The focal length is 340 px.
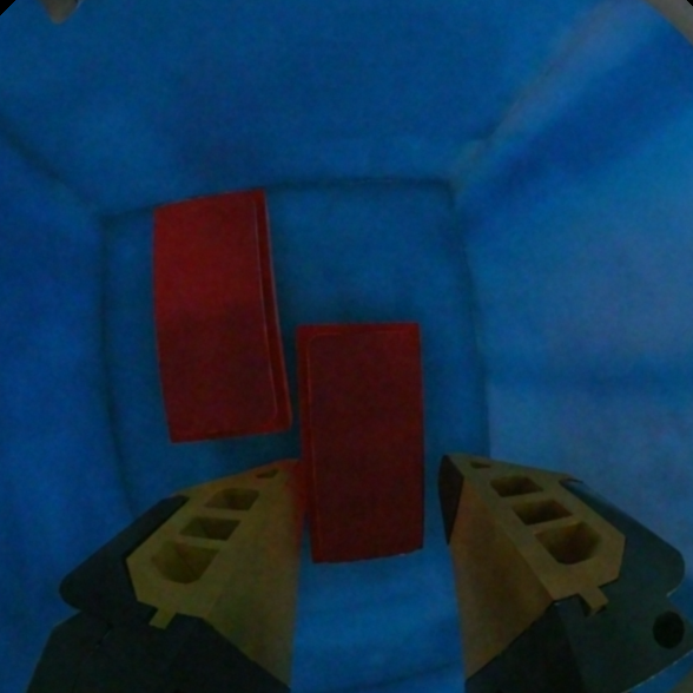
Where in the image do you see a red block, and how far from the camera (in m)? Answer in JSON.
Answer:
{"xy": [206, 239], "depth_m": 0.075}

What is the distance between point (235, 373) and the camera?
7.4cm

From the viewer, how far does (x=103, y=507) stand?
0.241 ft

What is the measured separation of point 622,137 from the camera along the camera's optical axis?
0.040 meters

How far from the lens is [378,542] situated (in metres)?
0.076

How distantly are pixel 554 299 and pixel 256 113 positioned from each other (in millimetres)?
85

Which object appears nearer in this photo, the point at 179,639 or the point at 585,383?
the point at 179,639

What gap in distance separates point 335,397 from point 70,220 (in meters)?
0.094

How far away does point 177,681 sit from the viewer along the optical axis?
21 millimetres

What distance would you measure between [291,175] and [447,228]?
0.183 ft

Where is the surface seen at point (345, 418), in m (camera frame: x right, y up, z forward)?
(0.000, -0.017, 0.077)

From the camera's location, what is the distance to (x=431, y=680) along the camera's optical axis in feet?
0.298

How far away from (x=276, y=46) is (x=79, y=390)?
0.323ft

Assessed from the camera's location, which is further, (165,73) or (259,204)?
(259,204)

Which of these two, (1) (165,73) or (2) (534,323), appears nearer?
(1) (165,73)

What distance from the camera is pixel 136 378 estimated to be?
0.303 feet

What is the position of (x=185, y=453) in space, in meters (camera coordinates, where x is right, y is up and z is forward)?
(-0.050, -0.033, 0.093)

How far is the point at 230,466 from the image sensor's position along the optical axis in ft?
0.311
